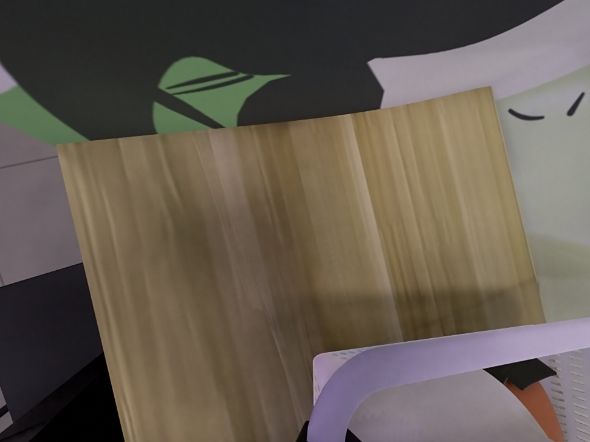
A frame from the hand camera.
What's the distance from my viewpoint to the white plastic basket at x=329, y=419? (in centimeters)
10.0 centimeters.

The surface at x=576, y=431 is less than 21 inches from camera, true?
Yes.

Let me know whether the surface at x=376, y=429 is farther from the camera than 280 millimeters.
No.

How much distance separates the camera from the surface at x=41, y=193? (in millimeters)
868 millimeters.

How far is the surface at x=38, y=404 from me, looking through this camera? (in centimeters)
39.4 centimeters.

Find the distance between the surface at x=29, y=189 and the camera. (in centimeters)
86.3 centimeters.

